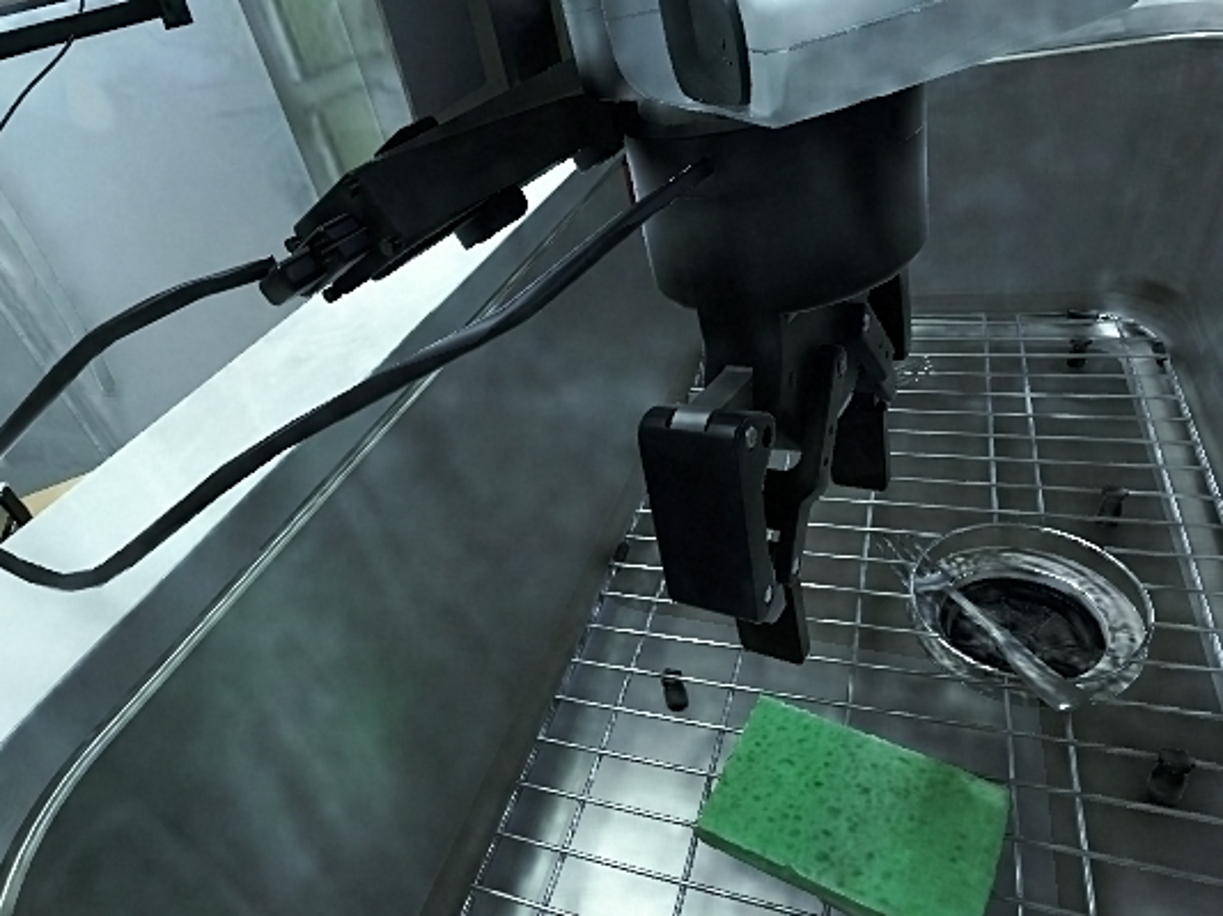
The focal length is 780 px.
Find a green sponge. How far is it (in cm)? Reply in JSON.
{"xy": [921, 811], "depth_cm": 33.9}
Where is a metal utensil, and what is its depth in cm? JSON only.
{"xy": [1035, 671], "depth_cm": 39.6}
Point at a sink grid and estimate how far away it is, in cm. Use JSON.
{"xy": [1180, 767], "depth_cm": 34.7}
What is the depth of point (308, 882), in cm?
29.6
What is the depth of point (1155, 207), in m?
0.597
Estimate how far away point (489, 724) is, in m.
0.409
